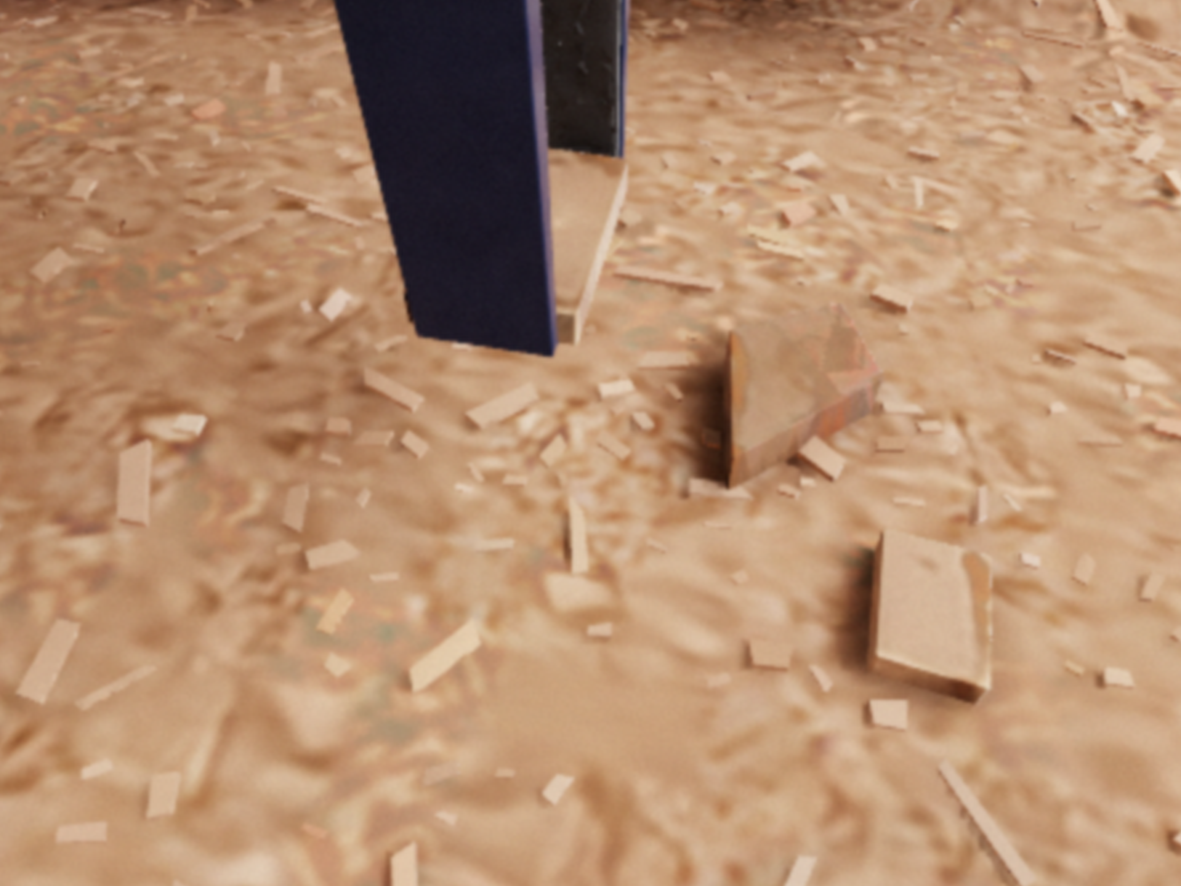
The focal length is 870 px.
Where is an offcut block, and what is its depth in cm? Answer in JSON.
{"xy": [770, 395], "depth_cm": 22.0}
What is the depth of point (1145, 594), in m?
0.198
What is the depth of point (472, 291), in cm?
15.2
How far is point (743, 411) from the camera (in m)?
0.216
